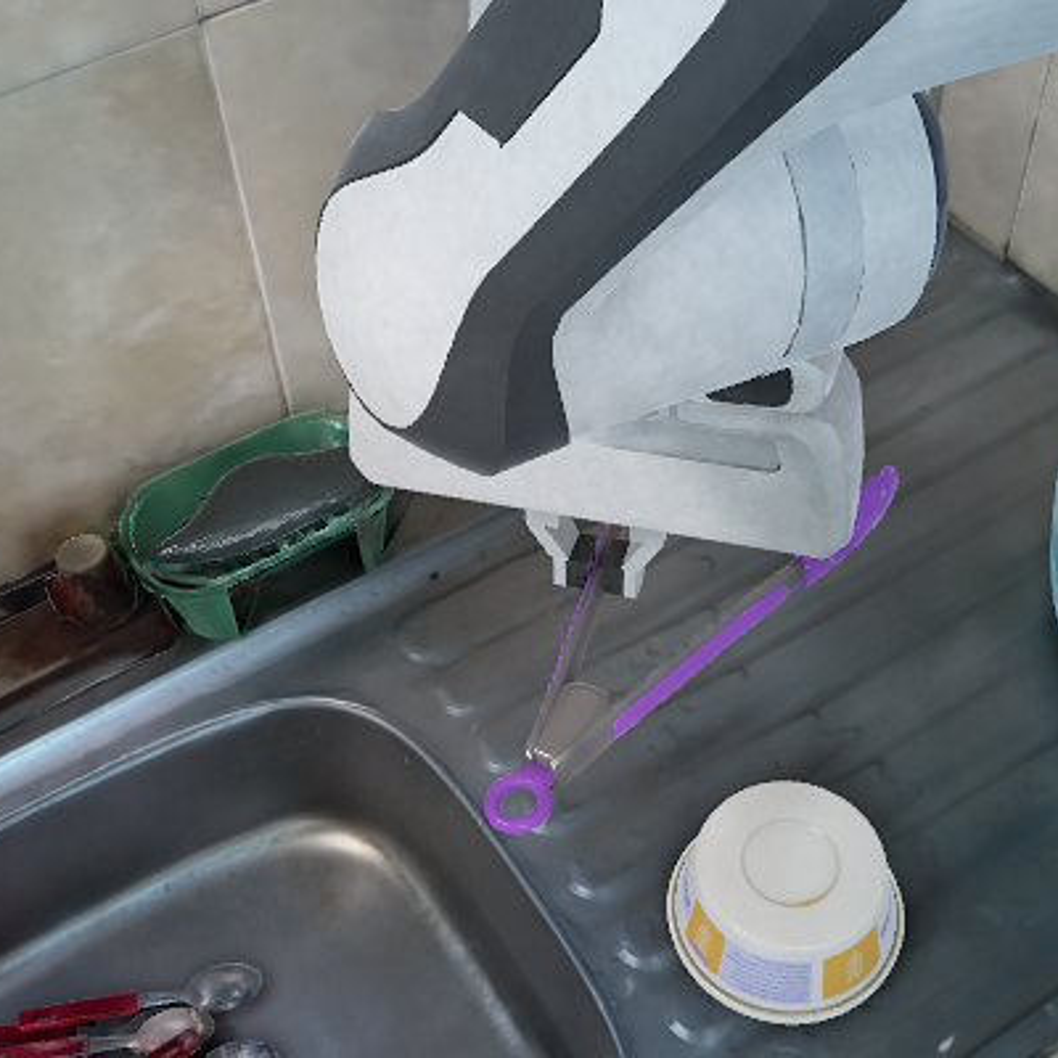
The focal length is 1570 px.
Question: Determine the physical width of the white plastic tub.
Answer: 108 millimetres

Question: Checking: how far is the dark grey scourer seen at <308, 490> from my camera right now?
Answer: 842 millimetres

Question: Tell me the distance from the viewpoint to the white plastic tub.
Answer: 704 millimetres

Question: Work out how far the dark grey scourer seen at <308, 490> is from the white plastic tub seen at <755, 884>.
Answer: 316 millimetres

